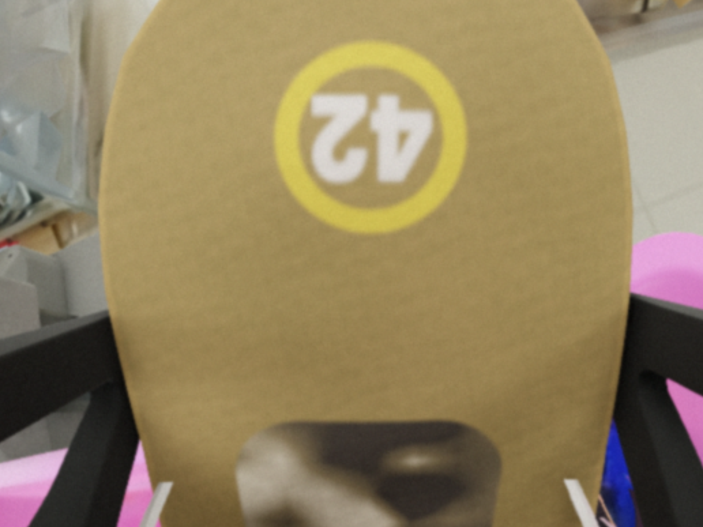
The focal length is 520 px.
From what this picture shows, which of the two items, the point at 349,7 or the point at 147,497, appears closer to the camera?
the point at 349,7

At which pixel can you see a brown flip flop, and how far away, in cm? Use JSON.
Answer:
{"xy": [372, 75], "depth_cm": 6.3}

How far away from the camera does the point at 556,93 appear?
6.3 cm

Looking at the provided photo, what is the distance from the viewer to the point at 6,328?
1.637 ft

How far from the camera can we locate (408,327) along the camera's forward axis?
72 millimetres

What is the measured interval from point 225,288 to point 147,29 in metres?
0.038

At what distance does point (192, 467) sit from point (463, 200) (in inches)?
2.42

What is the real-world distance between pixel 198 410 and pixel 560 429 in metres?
0.058

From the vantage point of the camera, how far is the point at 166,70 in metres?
0.063

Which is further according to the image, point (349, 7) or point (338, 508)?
point (338, 508)

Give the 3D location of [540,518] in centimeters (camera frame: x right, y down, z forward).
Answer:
(3.4, 4.7, 8.3)

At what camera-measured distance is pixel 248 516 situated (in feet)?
0.273

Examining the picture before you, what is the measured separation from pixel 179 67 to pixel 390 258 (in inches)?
1.52

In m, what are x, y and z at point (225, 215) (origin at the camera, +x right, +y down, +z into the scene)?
(-0.017, -0.006, 0.068)

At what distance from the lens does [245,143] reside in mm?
66

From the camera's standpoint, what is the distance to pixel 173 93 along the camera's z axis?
64mm

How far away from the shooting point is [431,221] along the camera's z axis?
6.8 cm

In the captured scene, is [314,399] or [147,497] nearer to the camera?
[314,399]
